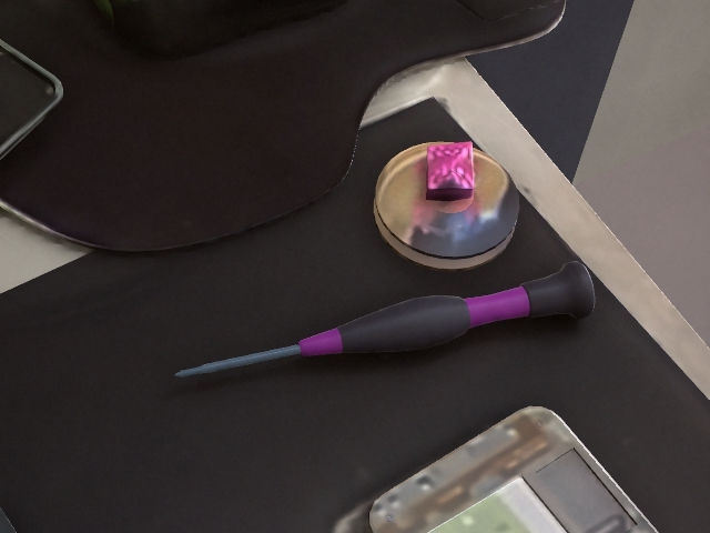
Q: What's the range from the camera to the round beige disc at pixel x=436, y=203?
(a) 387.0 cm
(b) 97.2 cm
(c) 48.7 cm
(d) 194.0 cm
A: (c) 48.7 cm
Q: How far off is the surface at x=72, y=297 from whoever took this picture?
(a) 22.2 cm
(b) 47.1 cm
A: (b) 47.1 cm
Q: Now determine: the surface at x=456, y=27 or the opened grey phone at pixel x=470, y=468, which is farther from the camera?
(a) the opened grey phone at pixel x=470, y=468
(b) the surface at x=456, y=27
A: (b) the surface at x=456, y=27
